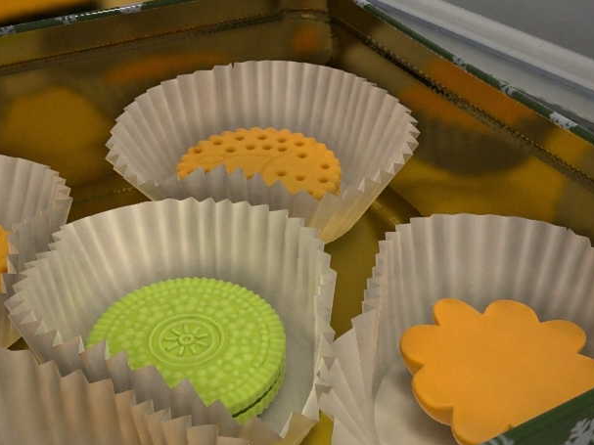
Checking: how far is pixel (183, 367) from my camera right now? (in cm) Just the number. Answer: 17.8
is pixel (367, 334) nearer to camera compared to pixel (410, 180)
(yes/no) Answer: Yes
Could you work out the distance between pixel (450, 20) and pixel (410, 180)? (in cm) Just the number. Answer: 14.4
